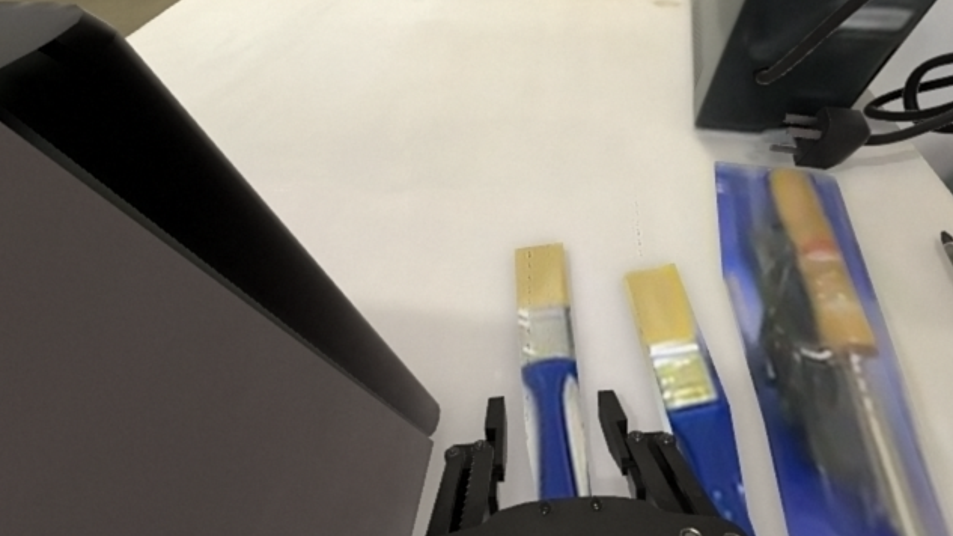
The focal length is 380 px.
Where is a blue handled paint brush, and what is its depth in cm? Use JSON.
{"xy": [548, 384], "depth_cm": 17.7}
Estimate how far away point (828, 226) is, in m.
0.207
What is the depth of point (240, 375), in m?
0.060
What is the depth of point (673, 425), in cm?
16.4
